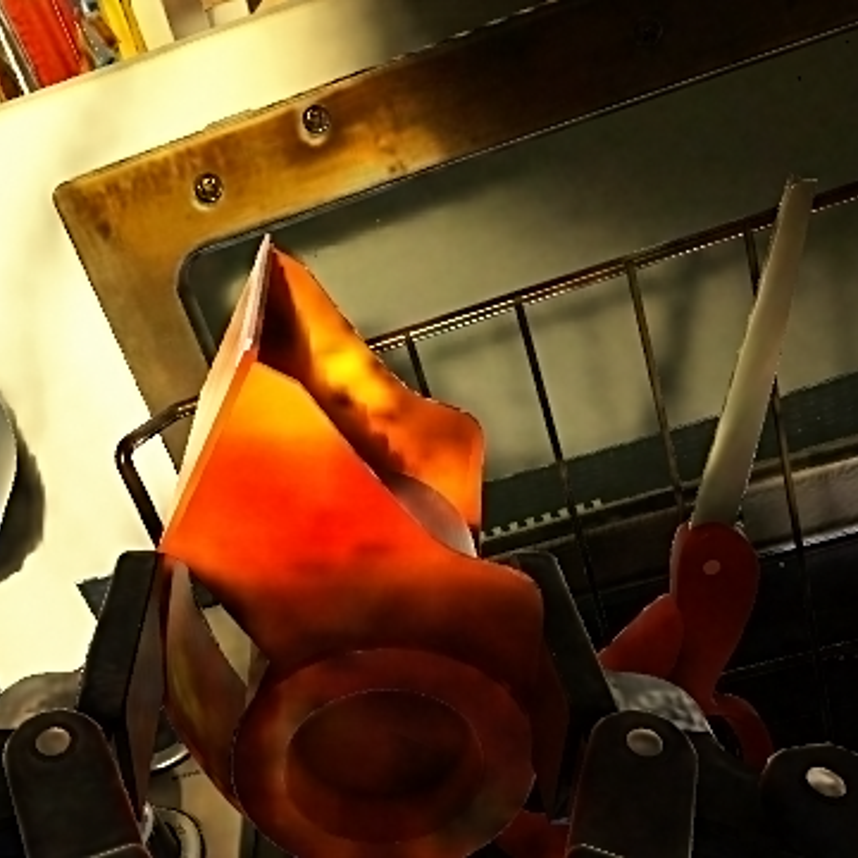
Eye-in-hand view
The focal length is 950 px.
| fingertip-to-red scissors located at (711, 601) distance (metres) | 0.130 |
